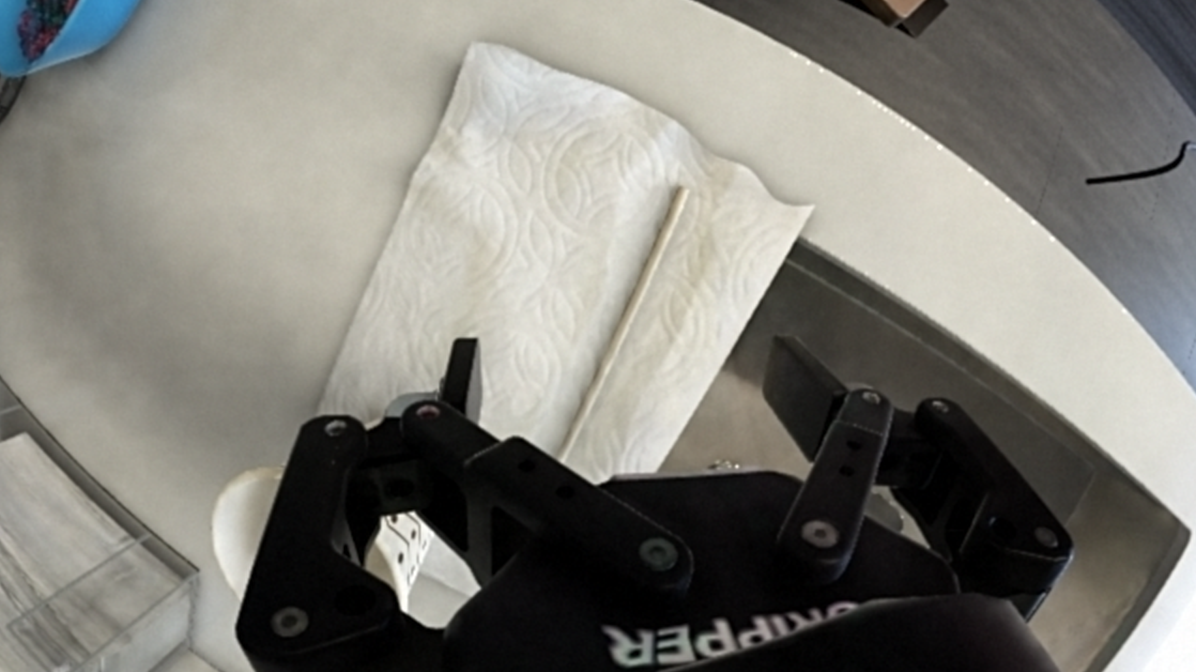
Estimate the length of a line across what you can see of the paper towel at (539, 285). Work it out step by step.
True span ~ 17.8 cm
Edge pixels: (396, 221), (720, 367)
Span in pixels = sqrt((720 - 396)**2 + (367 - 221)**2) = 355 px
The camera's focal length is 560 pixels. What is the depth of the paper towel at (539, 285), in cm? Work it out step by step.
Depth = focal length * true span / span in pixels = 560 * 17.8 / 355 = 28.1 cm
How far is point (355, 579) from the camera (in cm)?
7.0
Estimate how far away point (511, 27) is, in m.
0.257
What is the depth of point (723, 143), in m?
0.249
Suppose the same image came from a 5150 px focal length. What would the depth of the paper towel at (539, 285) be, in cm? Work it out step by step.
Depth = focal length * true span / span in pixels = 5150 * 17.8 / 355 = 258.2 cm
